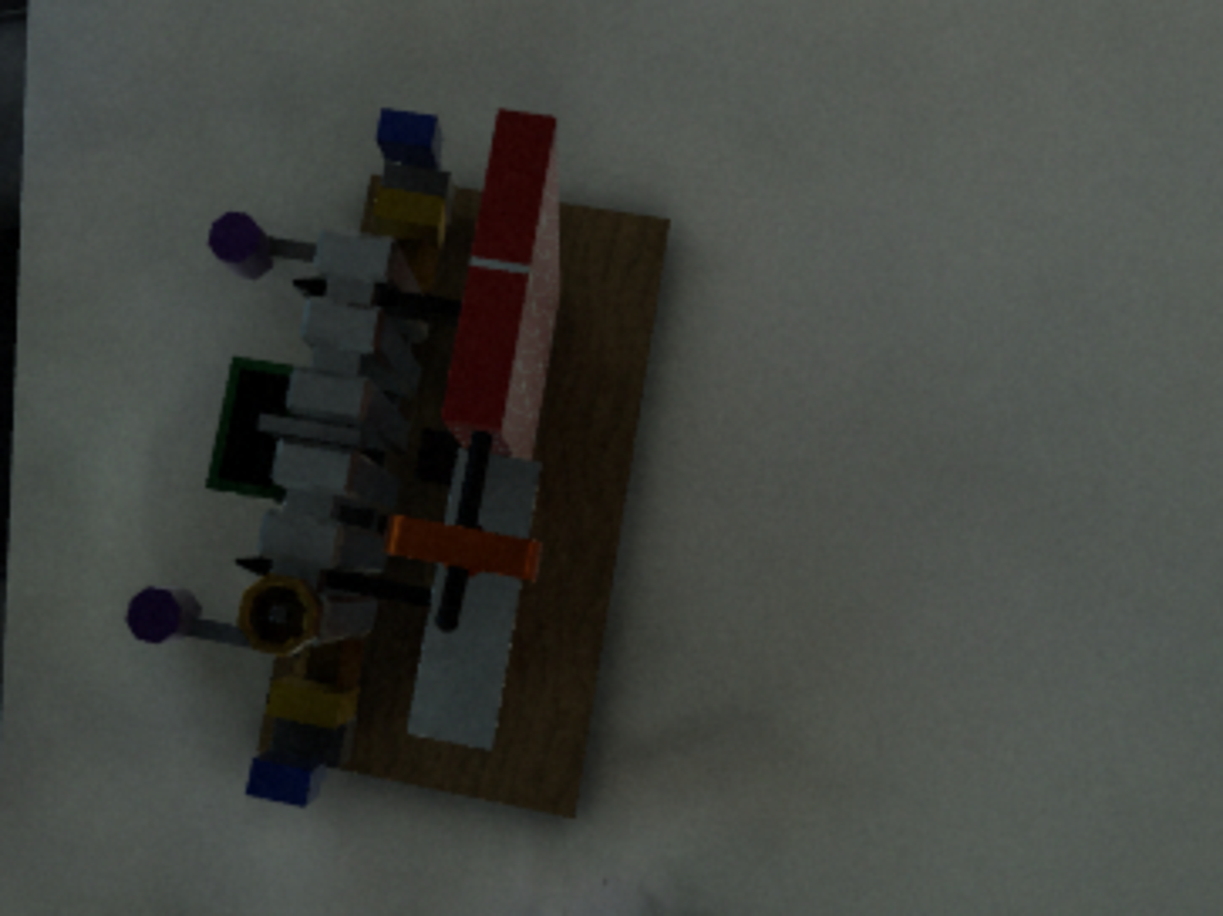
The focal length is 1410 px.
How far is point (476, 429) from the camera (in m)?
0.329
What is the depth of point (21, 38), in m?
0.642
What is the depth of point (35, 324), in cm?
56.5
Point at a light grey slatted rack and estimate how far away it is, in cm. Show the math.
Position in the image: (355, 496)
Opposite edges: (299, 649), (388, 236)
Apparent size = sqrt((388 - 299)**2 + (649 - 236)**2) = 422 px
True size ~ 12.0 cm
Distance from the camera = focal length * true size / apparent size = 1410 * 12.0 / 422 = 40.1 cm
